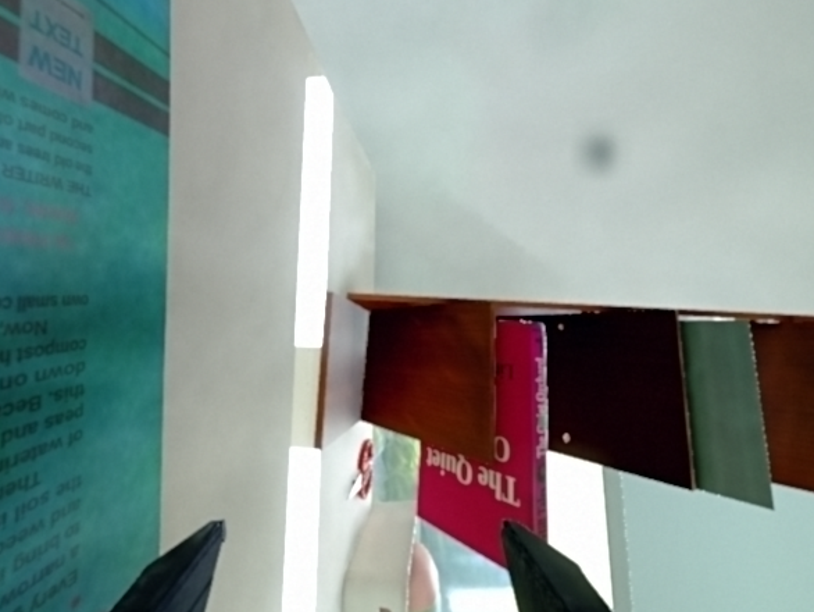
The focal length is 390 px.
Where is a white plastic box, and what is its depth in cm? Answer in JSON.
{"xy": [374, 577], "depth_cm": 52.8}
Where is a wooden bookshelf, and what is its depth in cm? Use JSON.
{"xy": [403, 369], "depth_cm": 53.4}
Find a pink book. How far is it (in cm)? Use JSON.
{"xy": [474, 520], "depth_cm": 40.9}
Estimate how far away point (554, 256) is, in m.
0.950
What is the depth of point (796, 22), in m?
0.917
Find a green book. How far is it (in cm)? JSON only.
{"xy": [716, 440], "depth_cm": 36.3}
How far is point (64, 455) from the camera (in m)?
0.110
